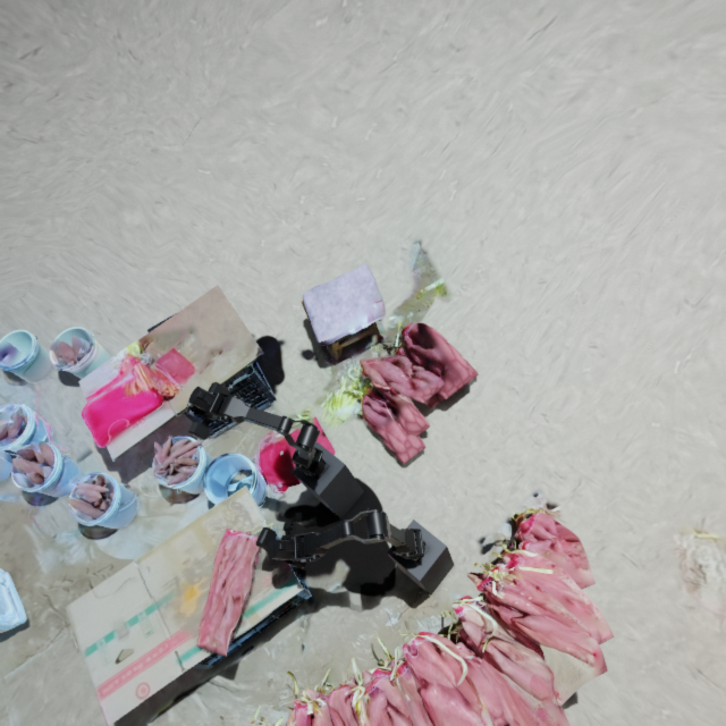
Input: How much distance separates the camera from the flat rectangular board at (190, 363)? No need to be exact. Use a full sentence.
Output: The flat rectangular board at (190, 363) has a depth from the camera of 2.7 meters.
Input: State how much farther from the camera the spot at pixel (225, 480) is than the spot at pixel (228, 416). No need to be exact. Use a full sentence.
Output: The distance from the camera to the spot at pixel (225, 480) minus the distance to the spot at pixel (228, 416) comes out to 0.7 meters.
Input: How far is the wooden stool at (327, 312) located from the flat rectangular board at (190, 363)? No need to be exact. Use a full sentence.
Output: The distance from the wooden stool at (327, 312) to the flat rectangular board at (190, 363) is 0.6 meters.
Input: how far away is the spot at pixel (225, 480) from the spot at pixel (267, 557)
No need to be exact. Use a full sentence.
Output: The distance separating the spot at pixel (267, 557) and the spot at pixel (225, 480) is roughly 0.5 meters.
